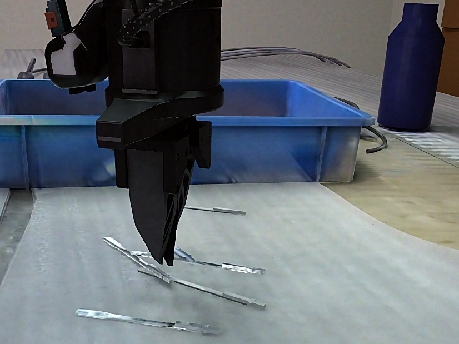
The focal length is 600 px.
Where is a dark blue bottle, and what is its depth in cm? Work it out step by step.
Location: (419, 74)
Edges: (403, 131), (421, 3)
Apparent span = √((421 - 403)² + (131 - 3)²) = 129 px
Real span ≈ 19.1 cm
Depth = focal length · real span / apparent span = 600 · 19.1 / 129 = 88.8 cm
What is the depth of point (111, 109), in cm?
32.7
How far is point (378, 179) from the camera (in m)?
0.70
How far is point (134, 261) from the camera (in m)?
0.47
